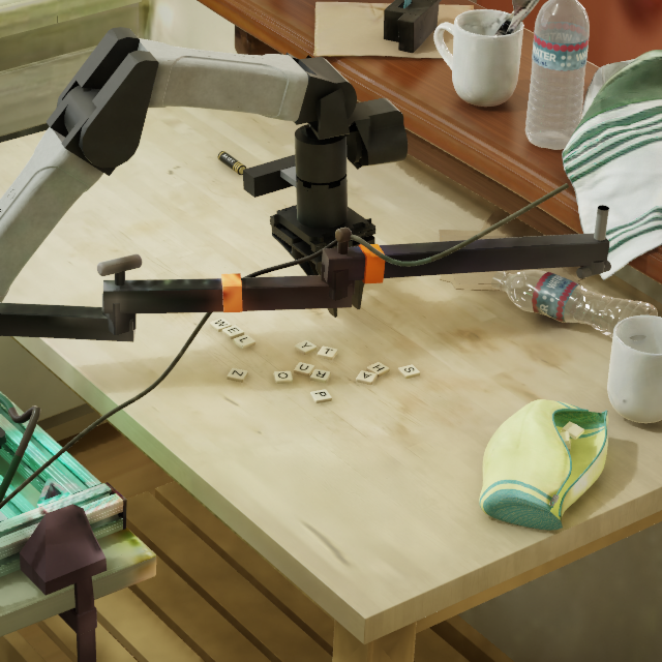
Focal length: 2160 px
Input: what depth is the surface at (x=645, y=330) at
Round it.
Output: 2.3 meters
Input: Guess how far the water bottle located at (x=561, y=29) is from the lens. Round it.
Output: 2.5 meters
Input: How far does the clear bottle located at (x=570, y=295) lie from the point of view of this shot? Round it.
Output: 2.5 meters
